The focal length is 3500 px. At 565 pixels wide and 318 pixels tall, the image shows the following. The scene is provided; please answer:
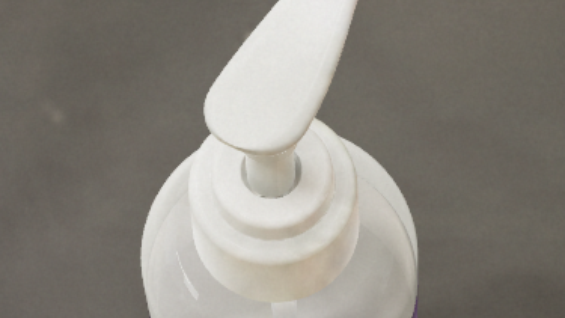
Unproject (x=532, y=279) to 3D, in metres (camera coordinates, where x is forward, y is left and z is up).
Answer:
(0.736, -0.053, -0.025)

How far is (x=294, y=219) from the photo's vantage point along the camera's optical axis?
549 mm

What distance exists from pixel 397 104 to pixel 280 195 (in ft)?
0.66

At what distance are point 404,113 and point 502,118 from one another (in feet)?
0.07

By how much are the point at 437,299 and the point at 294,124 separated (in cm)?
21.8

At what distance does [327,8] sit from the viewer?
20.83 inches

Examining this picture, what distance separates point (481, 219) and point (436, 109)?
0.03 meters

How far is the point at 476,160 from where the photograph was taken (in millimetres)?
747

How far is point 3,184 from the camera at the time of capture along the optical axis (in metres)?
0.75

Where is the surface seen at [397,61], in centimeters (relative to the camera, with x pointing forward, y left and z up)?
(75.6, -2.5, 2.1)

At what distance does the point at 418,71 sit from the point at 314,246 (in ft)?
0.67

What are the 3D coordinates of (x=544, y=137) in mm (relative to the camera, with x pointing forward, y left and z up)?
(748, -56, 5)

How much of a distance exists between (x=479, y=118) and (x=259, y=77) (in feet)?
0.75

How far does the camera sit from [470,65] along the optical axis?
75.5 cm

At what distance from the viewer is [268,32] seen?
20.80 inches

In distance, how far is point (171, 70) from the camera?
29.80 inches

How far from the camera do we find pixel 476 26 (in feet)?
2.49

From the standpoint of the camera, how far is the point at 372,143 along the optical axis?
0.75m
